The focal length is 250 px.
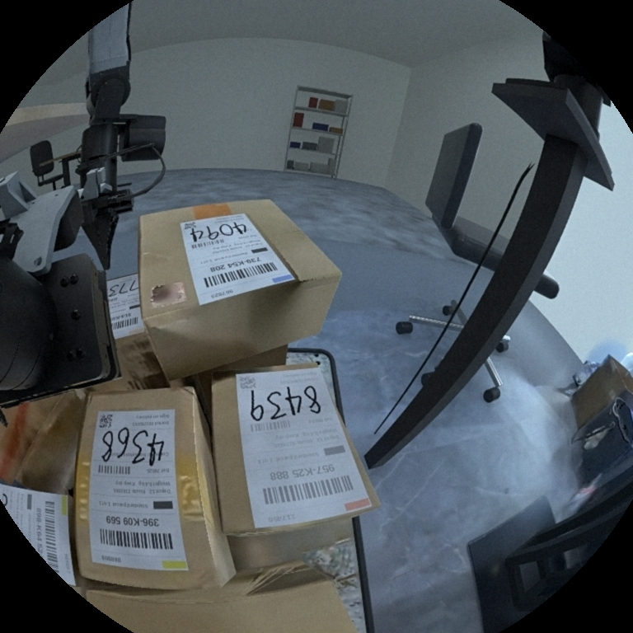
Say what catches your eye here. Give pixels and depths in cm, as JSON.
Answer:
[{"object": "furniture", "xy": [468, 138], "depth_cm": 46.2}, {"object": "parcel", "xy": [202, 278], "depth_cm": 17.6}]

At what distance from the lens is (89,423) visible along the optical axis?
137 mm

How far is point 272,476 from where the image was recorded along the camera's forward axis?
0.144 metres

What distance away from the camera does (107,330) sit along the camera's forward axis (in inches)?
4.14

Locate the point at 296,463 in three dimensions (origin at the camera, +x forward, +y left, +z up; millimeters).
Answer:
(155, 14, -103)

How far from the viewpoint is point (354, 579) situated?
23.0 cm

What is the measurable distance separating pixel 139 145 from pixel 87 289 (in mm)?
285

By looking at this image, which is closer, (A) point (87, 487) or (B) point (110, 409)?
(A) point (87, 487)

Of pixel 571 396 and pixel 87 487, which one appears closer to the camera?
pixel 87 487

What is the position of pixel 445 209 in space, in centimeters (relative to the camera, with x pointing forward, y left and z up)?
(60.7, -36.6, 30.3)

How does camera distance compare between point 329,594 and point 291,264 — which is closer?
point 329,594

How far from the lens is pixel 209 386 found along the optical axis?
304 millimetres

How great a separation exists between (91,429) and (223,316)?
15.6 cm

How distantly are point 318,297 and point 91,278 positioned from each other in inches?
7.23

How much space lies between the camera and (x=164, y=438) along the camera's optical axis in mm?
152

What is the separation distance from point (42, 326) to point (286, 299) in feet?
0.574

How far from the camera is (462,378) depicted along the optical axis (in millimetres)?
317

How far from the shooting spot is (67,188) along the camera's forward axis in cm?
8.8
